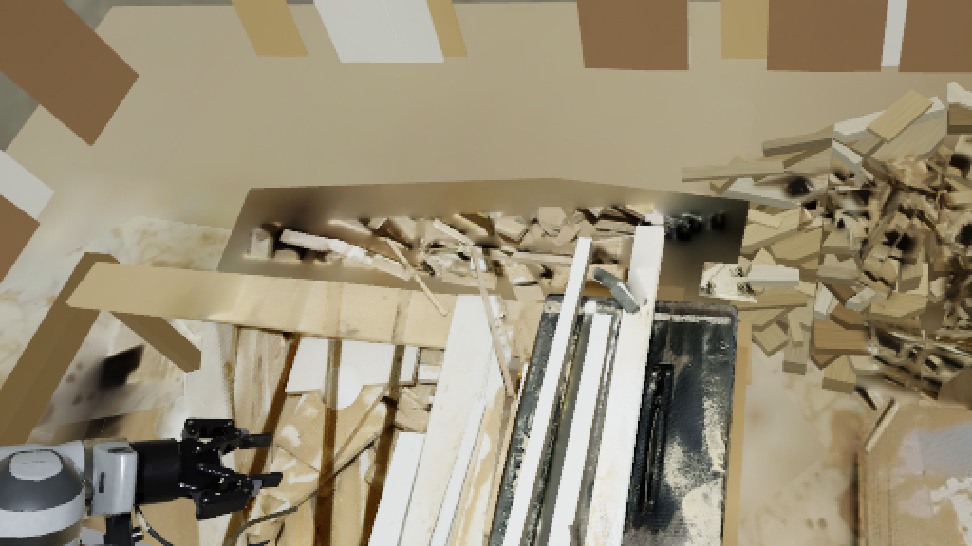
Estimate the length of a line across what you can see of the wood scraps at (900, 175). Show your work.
Real size ≈ 16.6 cm
Edge pixels: (869, 174), (937, 178)
Size in pixels = √((937 − 869)² + (178 − 174)²) = 68 px
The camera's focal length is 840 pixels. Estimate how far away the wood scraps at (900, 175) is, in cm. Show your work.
Depth = focal length × real size ÷ size in pixels = 840 × 16.6 ÷ 68 = 205.1 cm
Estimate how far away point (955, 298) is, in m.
2.157
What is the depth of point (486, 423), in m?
1.559
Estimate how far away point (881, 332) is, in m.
2.114
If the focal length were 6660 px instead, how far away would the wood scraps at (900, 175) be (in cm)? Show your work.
Depth = focal length × real size ÷ size in pixels = 6660 × 16.6 ÷ 68 = 1625.8 cm
